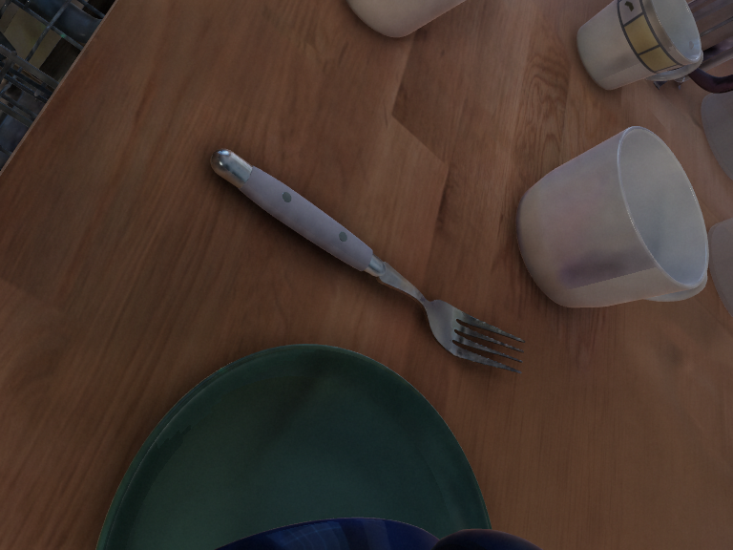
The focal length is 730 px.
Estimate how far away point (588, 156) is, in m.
0.439
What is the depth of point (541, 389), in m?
0.440
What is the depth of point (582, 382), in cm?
47.2
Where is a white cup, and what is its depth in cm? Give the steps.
Location: (647, 49)
Opposite edges: (577, 50), (698, 31)
Span in the image = sqrt((698 - 577)^2 + (50 - 31)^2) = 122 px
Real span ≈ 10.3 cm
Depth = focal length * real span / span in the image = 730 * 10.3 / 122 = 61.6 cm
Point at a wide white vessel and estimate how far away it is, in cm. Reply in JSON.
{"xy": [632, 241], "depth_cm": 40.5}
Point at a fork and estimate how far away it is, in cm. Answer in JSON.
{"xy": [226, 162], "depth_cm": 31.7}
